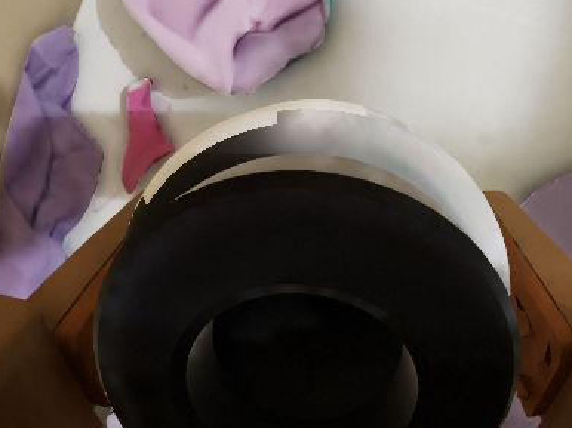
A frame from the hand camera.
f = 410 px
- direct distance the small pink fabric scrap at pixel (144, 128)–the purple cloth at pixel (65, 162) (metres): 0.060
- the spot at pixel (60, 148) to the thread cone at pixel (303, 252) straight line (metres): 0.247
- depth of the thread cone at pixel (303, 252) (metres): 0.025
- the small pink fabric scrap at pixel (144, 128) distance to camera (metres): 0.216
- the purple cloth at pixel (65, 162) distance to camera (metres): 0.227
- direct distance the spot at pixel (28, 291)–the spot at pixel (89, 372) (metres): 0.236
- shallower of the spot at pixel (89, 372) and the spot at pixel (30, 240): spot at pixel (89, 372)
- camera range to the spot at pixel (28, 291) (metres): 0.225
